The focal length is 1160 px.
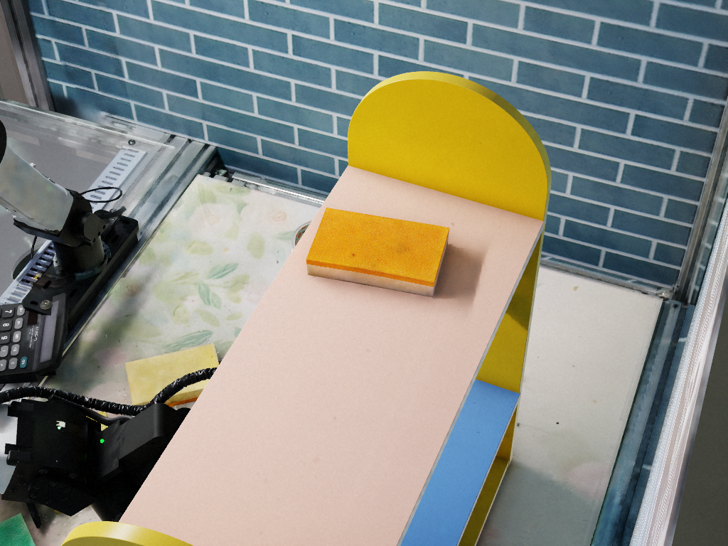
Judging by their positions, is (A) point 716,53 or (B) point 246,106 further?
(B) point 246,106

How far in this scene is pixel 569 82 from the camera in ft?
4.75

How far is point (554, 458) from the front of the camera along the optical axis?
1.39 m

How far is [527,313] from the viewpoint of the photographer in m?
1.18

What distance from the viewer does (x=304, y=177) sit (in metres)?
1.75

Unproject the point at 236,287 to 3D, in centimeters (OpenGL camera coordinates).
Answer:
(-17.4, -2.0, -158.2)

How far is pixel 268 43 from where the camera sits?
5.218 ft

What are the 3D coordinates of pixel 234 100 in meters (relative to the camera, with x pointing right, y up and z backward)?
(-0.188, 0.251, -1.694)

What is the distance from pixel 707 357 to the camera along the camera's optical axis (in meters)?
0.36

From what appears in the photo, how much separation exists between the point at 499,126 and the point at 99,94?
3.130 feet

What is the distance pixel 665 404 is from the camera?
1453mm

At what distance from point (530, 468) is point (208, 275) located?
519 millimetres

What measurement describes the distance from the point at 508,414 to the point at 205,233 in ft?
1.93

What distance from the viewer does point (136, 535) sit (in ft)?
2.34

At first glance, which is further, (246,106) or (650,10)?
(246,106)

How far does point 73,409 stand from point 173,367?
0.45 meters

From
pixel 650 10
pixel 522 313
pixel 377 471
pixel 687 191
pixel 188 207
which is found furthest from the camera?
pixel 188 207
